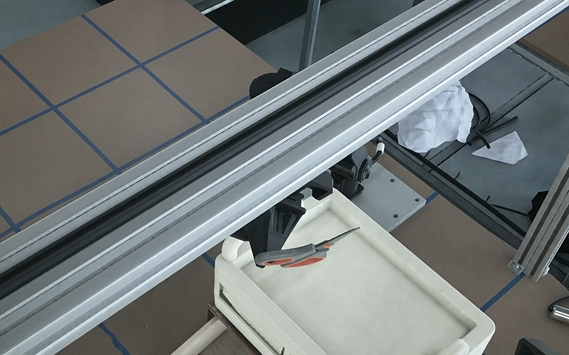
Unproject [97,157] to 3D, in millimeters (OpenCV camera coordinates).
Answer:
(-398, -43, 1664)

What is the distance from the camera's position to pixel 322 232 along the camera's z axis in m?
1.216

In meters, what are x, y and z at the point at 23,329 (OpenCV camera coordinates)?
(-0.130, 0.076, 0.390)

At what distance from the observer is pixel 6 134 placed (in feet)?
5.524

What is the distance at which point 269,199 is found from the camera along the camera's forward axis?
48.7cm

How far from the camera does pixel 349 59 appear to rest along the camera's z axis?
563 millimetres

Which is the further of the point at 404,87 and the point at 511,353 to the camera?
the point at 511,353

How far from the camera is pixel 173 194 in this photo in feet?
1.482

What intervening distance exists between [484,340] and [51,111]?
1095mm

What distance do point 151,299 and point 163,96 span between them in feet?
1.810

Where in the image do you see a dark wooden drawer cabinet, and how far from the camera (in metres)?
(213, 309), 1.203 metres

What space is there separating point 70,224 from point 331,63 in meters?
0.215

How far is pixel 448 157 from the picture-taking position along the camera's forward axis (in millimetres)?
2719

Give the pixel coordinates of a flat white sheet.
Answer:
(500, 152)

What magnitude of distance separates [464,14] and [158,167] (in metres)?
0.271

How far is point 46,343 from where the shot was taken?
41.1cm

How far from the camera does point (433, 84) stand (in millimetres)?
578

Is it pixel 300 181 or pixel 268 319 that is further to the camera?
pixel 268 319

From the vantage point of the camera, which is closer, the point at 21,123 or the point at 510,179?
the point at 21,123
